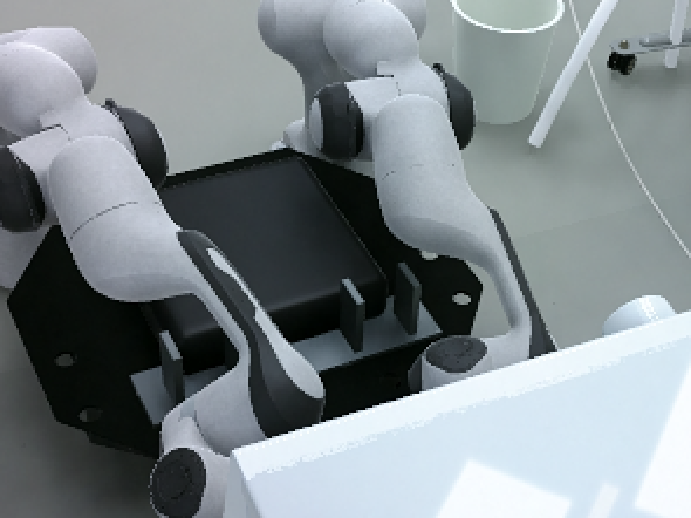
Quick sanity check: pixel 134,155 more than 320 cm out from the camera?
no
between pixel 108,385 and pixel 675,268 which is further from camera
pixel 675,268
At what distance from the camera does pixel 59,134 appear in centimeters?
approximately 157 cm
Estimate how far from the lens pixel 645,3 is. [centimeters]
approximately 274 cm
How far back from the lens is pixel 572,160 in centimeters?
approximately 233 cm
